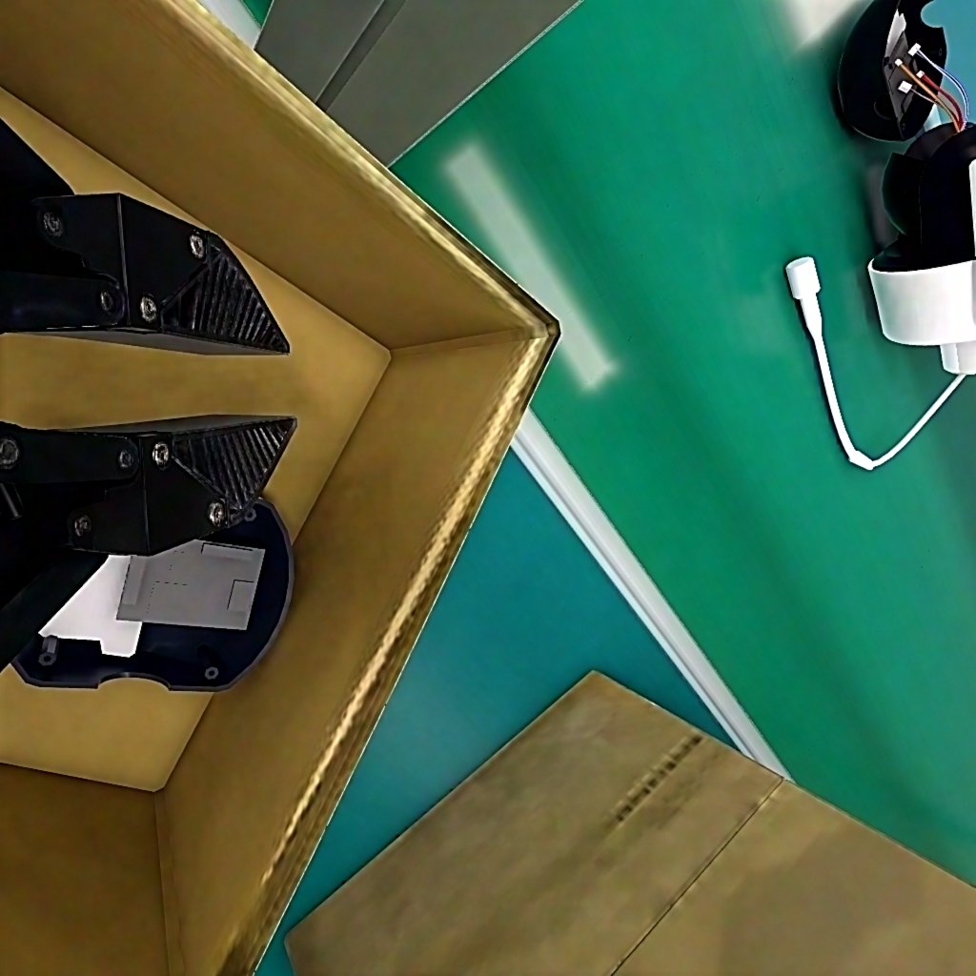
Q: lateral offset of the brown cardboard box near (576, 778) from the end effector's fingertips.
Right: 107 mm.

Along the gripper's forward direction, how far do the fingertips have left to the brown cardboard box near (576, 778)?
174 mm.

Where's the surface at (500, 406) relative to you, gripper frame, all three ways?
Right: 72 mm, down: 7 mm, forward: 47 mm.

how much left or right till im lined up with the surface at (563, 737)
Right: 100 mm.

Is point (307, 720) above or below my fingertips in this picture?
Below.

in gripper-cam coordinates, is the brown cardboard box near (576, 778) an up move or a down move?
Down.

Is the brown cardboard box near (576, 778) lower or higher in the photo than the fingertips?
Lower.

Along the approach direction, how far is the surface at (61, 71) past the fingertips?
35 mm.

